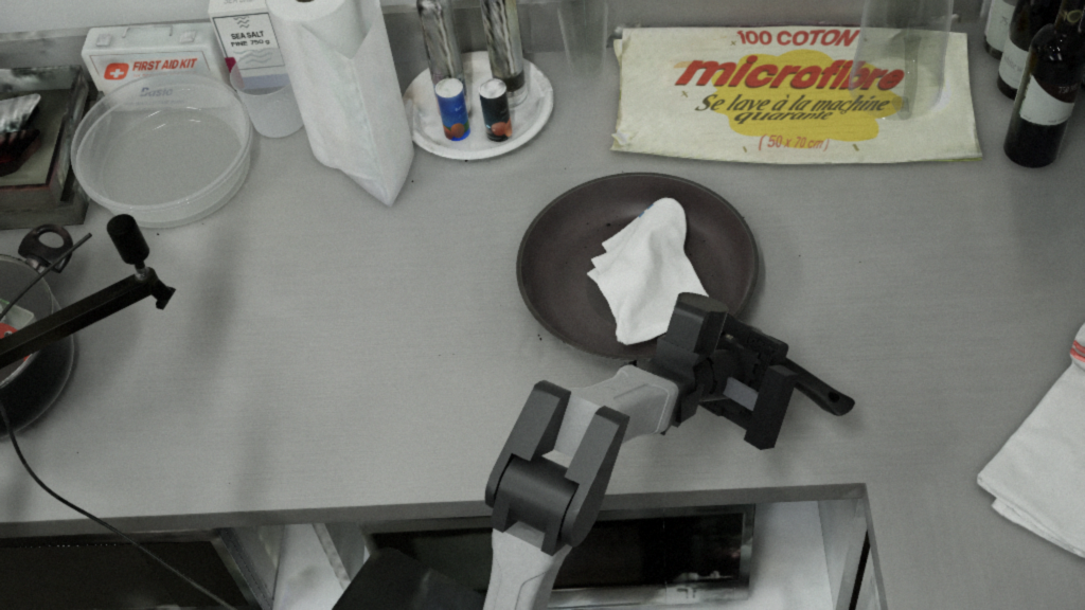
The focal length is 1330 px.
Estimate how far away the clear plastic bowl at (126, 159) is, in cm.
187.1
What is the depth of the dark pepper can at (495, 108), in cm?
202.7
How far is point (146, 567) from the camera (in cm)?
181.8
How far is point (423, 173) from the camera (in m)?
1.927
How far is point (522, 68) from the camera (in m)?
1.941
